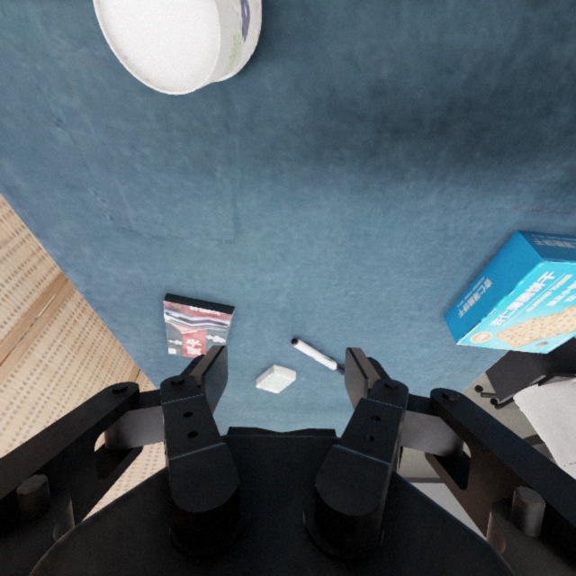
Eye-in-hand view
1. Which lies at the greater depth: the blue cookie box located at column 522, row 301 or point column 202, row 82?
the blue cookie box located at column 522, row 301
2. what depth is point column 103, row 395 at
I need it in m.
0.095 meters
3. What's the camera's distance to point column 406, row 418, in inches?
3.9 inches
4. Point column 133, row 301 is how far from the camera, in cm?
41.8 centimeters
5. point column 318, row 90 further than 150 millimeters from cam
yes
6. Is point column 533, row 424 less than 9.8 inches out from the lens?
no
